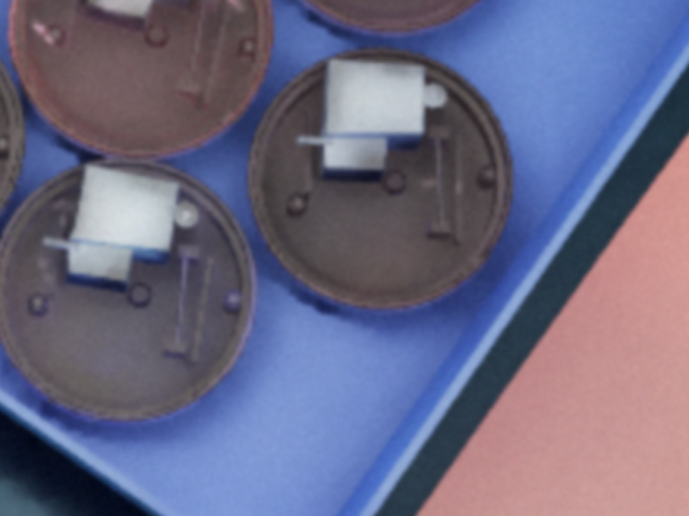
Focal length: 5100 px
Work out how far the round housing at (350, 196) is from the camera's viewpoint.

4.1 feet

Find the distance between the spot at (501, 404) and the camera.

4.1 feet

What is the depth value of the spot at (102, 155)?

4.1 feet

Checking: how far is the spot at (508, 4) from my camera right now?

4.1 feet

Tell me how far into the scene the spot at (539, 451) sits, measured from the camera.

4.1 feet

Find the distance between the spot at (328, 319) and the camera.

4.1 feet

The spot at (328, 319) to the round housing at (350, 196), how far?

0.1 feet

